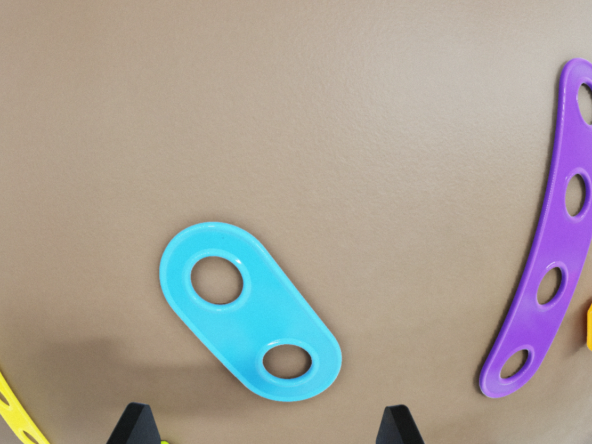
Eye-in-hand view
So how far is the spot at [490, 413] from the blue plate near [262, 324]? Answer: 173 mm
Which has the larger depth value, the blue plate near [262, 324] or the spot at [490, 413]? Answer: the spot at [490, 413]
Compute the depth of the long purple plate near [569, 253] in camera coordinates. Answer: 129 mm
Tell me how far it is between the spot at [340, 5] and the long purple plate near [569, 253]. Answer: 172 mm
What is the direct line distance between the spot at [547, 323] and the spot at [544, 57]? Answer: 147 mm
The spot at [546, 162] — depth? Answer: 123 mm
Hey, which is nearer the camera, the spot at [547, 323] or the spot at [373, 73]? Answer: the spot at [373, 73]
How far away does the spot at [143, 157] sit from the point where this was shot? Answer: 120 mm
